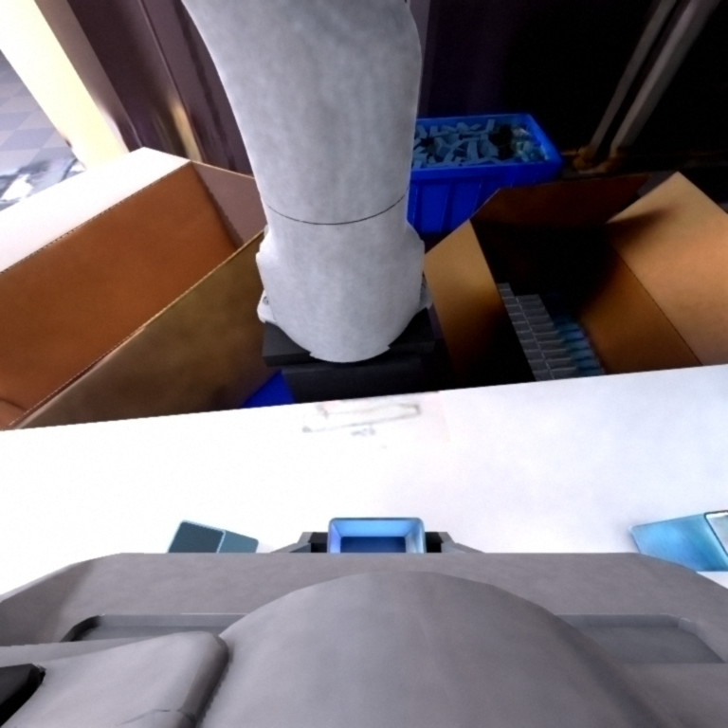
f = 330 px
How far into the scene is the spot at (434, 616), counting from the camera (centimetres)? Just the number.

3.7

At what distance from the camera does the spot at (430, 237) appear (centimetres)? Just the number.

145.9

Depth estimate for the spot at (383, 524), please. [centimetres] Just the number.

15.6

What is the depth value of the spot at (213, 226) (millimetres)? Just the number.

828

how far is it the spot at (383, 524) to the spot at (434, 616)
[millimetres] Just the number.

128

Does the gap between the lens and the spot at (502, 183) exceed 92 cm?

yes

